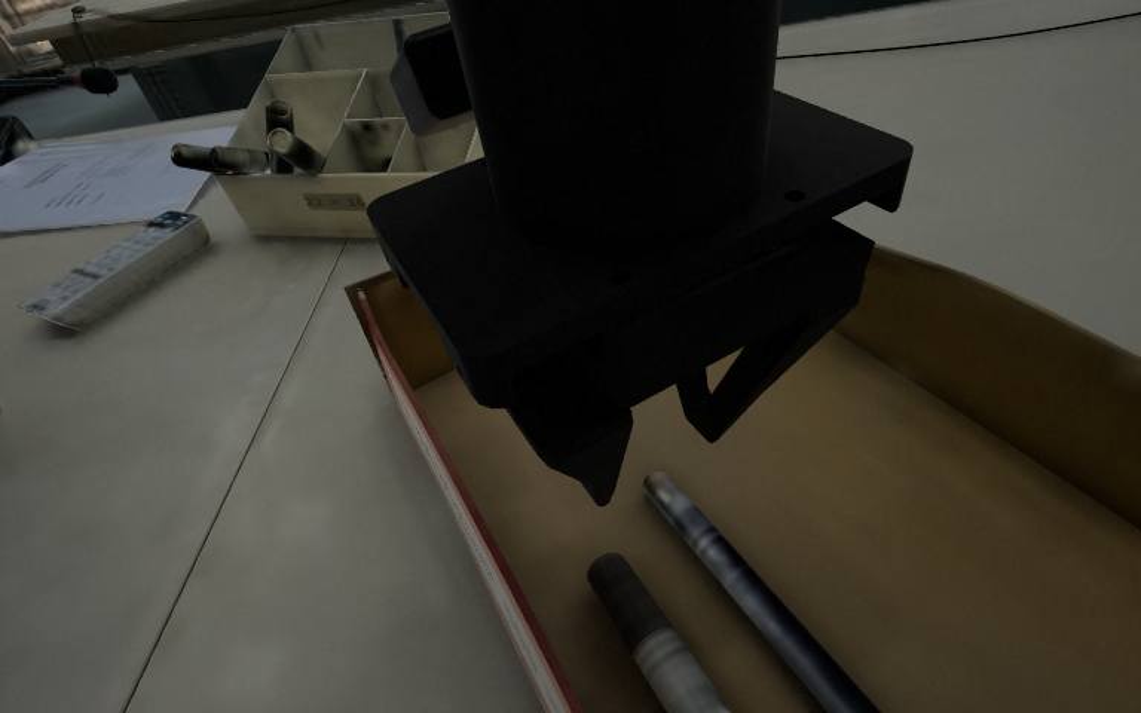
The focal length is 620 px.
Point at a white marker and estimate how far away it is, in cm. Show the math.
Location: (670, 664)
Edge pixels: (631, 656), (674, 628)
Size in pixels = √((674 − 631)² + (656 − 628)²) = 51 px
Physical size ≈ 1.8 cm
Distance from the camera = focal length × physical size ÷ size in pixels = 620 × 1.8 ÷ 51 = 21.9 cm
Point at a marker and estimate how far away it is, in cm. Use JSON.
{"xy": [293, 146], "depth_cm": 42.4}
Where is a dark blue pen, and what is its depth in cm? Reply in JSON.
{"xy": [852, 698], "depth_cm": 19.9}
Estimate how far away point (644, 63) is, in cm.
9.0
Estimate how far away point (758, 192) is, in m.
0.12
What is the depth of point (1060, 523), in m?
0.24
